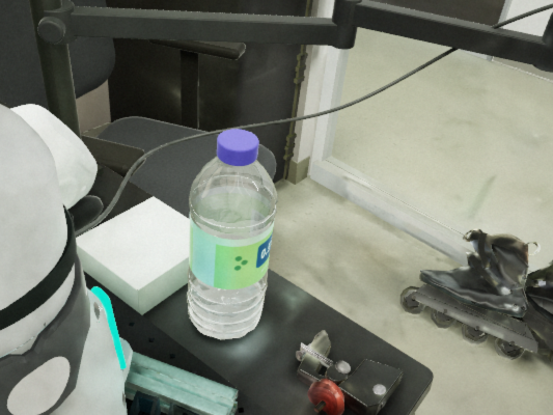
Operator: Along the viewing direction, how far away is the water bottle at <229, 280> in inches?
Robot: 17.6 in.
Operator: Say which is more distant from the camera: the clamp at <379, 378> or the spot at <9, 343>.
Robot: The clamp at <379, 378>.
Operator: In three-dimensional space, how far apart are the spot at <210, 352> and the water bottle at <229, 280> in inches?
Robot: 3.4 in.
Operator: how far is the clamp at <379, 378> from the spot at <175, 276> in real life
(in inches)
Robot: 8.1 in.
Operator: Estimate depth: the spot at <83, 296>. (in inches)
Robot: 12.0 in.
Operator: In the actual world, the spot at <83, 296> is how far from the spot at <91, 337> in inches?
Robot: 1.9 in.
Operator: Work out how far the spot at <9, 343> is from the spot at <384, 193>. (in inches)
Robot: 70.6 in.
